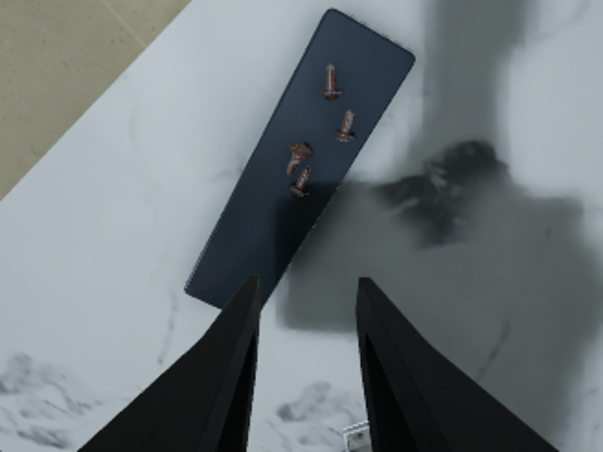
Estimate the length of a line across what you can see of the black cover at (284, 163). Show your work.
Physical span ≈ 3.2 cm
Endpoints: (255, 148), (336, 190)
Span in pixels = √((336 - 255)² + (190 - 148)²) = 91 px
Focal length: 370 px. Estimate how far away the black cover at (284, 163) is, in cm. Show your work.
Distance = focal length × physical span / span in pixels = 370 × 3.2 / 91 = 13.0 cm
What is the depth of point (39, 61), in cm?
91.6
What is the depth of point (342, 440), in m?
0.189
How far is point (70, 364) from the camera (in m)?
0.181
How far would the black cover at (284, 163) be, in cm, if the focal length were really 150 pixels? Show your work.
Distance = focal length × physical span / span in pixels = 150 × 3.2 / 91 = 5.3 cm
